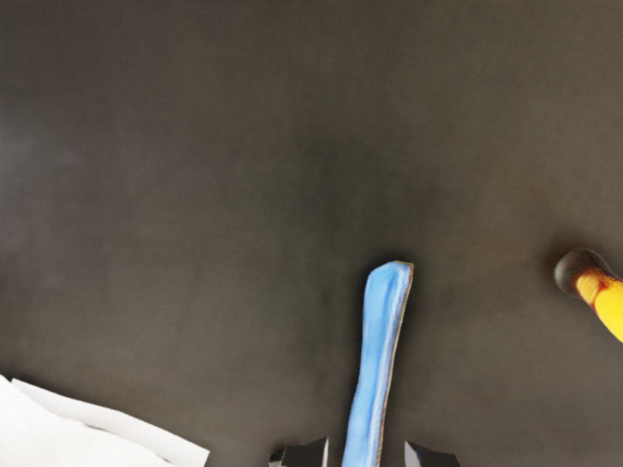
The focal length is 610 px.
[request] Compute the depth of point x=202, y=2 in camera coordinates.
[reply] Somewhere near 200 millimetres.
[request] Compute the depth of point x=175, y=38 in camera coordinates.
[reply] Somewhere near 203 millimetres.
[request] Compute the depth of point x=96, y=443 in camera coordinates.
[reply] Somewhere near 229 millimetres.
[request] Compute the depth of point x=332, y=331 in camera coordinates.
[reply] Somewhere near 226 millimetres.
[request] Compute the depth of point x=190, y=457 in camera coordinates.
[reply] Somewhere near 241 millimetres.
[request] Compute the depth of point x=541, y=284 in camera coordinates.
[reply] Somewhere near 217 millimetres.
